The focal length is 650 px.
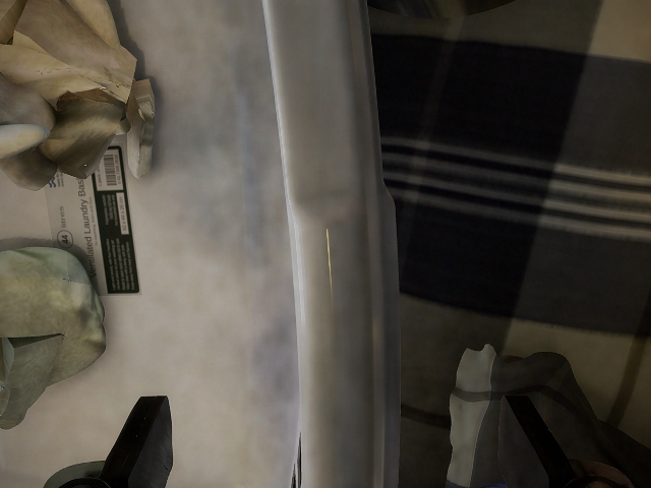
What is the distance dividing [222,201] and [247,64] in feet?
0.298

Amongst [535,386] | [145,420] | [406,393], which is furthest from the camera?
[406,393]

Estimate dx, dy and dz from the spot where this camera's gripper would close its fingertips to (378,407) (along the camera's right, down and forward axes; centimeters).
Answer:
(1.3, 0.2, 0.3)

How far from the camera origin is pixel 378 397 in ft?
0.614

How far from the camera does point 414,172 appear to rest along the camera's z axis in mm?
400

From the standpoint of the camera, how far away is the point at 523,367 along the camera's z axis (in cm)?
34.5

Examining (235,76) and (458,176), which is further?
(235,76)

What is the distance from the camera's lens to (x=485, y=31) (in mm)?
376

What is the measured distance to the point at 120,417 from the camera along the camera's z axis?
48.0 cm

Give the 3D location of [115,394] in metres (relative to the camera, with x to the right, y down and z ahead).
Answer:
(-0.155, 0.111, 0.476)

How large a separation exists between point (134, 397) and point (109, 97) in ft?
0.718

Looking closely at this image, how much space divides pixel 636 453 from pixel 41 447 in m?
0.416

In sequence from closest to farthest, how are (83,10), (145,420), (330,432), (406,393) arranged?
(145,420) → (330,432) → (83,10) → (406,393)

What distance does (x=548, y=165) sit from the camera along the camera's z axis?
375 mm

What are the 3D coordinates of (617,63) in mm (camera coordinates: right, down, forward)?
(161, -99, 356)

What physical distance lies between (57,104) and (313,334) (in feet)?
0.852

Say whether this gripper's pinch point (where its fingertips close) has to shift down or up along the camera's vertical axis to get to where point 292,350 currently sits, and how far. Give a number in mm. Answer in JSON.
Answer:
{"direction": "down", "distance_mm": 28}

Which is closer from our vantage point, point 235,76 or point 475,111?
point 475,111

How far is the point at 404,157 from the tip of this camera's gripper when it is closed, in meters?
0.243

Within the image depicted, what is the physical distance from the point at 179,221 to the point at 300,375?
281 millimetres

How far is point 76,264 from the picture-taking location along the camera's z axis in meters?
0.432

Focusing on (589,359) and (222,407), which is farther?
(222,407)

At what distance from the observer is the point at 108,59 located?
14.62 inches

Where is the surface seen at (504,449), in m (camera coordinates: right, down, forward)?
(0.046, 0.054, 0.168)

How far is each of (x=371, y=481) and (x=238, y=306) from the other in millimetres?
275

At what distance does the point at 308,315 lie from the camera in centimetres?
17.0

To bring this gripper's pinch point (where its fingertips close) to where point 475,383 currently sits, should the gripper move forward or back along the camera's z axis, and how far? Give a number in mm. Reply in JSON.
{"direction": "forward", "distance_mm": 169}
